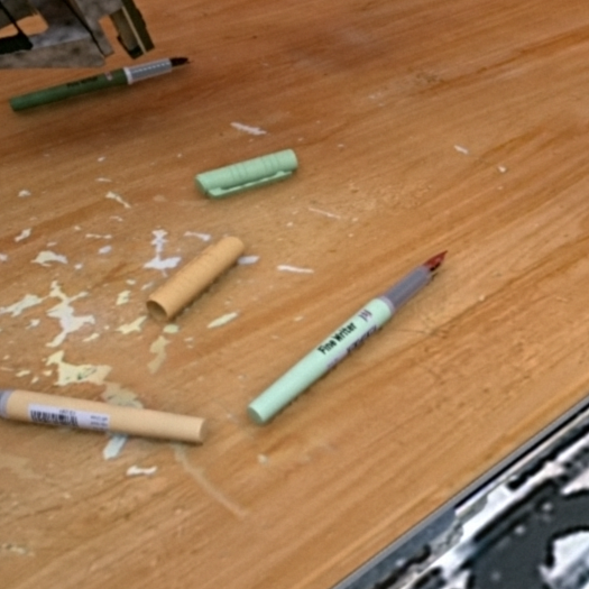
What is the true 3D distance from the orange pen cap at (203, 276) to the spot at pixel (338, 191)?
10.7 cm
How far off is the spot at pixel (386, 475) from whoever took this picture?
27.6 cm
As seen in the photo, which lies farther from the camera: the spot at pixel (401, 451) or the light green pen cap at (208, 186)?
the light green pen cap at (208, 186)
Give me the range from the camera to the orange pen cap at (203, 276).
36.6 cm
Assess if the spot at pixel (343, 104) is at a larger distance from the camera than the spot at pixel (356, 266). (Y/N)
Y
does the spot at pixel (338, 191) sit further than 32 cm away from the lens
(Y/N)
Y
Need the closer of the spot at pixel (249, 204) and the spot at pixel (245, 290) to the camera.
the spot at pixel (245, 290)
